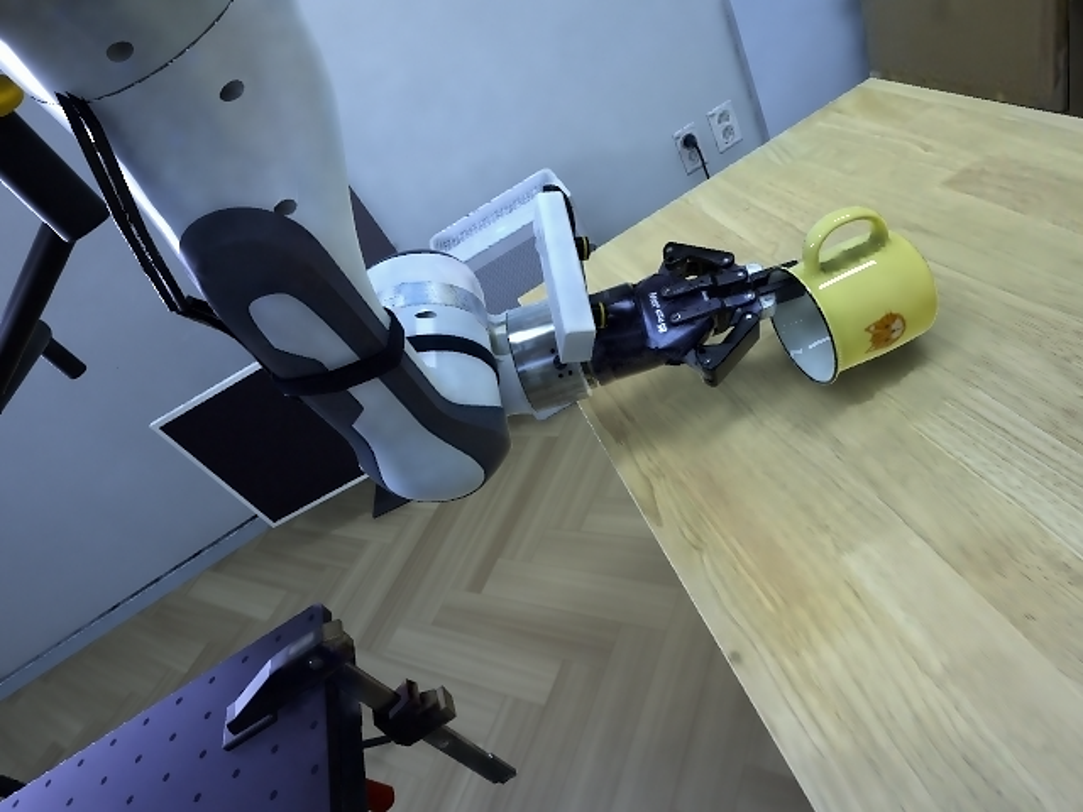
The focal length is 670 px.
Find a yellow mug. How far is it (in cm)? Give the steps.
Position in the image: (867, 290)
Edge pixels: (775, 328), (918, 250)
Size in pixels = sqrt((918 - 775)^2 + (328 - 250)^2) = 163 px
Actual size: about 11.8 cm
Depth = focal length * actual size / size in pixels = 670 * 11.8 / 163 = 48.5 cm
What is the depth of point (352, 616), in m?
1.634
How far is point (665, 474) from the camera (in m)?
0.534
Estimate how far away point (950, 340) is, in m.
0.493
